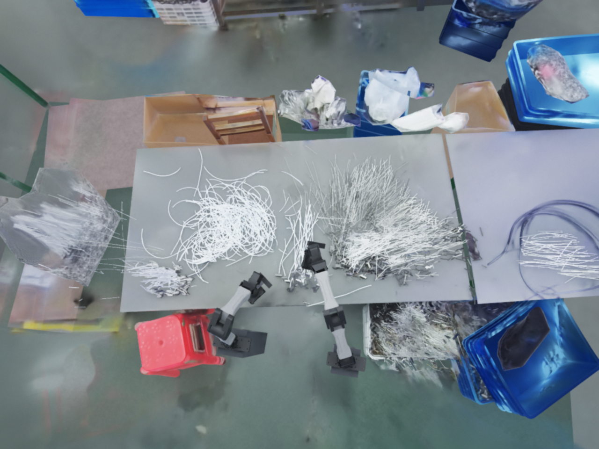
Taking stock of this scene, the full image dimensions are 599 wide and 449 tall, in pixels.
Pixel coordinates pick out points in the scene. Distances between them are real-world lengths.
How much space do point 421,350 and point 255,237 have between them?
1.20m

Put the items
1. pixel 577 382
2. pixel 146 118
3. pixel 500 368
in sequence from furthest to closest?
pixel 146 118, pixel 500 368, pixel 577 382

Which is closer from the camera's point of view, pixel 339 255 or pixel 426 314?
pixel 339 255

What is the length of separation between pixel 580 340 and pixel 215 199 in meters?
2.12

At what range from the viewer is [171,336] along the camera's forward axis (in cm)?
229.6

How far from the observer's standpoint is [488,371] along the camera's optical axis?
2.20 metres

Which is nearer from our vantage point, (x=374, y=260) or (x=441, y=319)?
(x=374, y=260)

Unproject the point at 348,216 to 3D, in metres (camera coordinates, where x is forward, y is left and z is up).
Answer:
(2.263, -0.274, 0.043)

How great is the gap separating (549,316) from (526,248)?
51.5cm

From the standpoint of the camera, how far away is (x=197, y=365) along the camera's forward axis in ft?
9.03

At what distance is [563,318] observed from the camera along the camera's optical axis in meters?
2.17

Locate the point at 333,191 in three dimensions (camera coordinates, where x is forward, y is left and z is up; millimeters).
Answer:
(2336, -199, 194)

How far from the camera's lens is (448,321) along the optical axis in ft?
8.15

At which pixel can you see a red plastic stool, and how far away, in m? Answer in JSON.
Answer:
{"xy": [184, 350], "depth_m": 2.267}

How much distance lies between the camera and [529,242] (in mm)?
2118

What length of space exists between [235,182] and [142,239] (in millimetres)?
633

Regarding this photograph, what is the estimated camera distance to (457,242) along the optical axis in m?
2.13

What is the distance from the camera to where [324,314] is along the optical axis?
1780 millimetres
